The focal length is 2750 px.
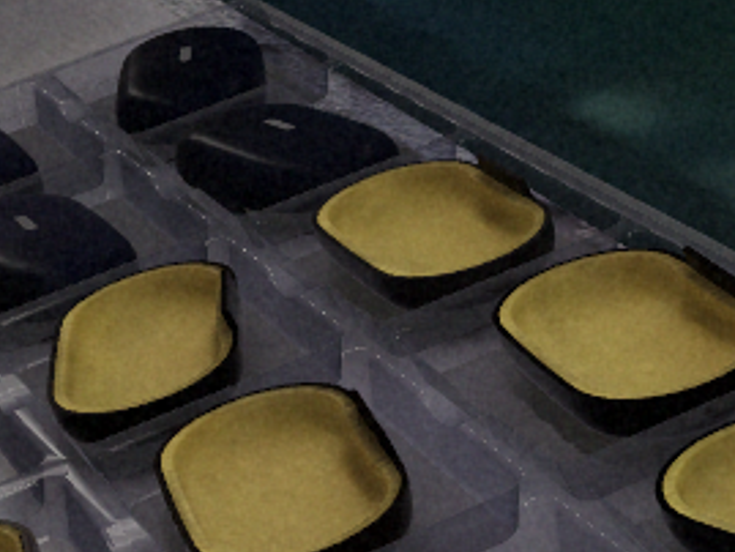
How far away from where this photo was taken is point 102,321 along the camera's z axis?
26.75 inches

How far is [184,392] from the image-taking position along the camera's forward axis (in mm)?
609

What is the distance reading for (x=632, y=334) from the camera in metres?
0.594

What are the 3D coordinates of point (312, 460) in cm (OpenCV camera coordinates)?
(-1.1, 3.9, 58.0)

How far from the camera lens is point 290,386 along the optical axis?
595mm

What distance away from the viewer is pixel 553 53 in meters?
0.816

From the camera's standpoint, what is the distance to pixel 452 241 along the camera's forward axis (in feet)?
2.212

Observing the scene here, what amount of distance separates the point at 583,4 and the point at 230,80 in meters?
0.115

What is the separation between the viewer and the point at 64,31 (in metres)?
0.985

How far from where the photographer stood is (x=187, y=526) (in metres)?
0.546

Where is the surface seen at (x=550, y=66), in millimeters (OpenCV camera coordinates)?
(54, -61, 805)

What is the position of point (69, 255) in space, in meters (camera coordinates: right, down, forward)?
(-0.076, -0.005, 0.711)

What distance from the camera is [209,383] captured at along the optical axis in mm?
613
